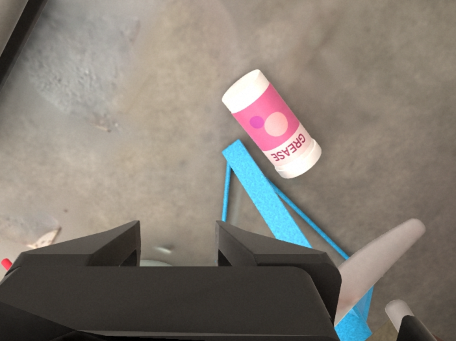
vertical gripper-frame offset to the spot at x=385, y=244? Down 73 mm
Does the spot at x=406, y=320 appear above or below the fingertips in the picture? Below
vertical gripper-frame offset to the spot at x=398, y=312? Down 140 mm
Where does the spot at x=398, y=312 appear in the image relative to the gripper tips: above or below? Below
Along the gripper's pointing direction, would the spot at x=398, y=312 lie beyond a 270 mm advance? Nope
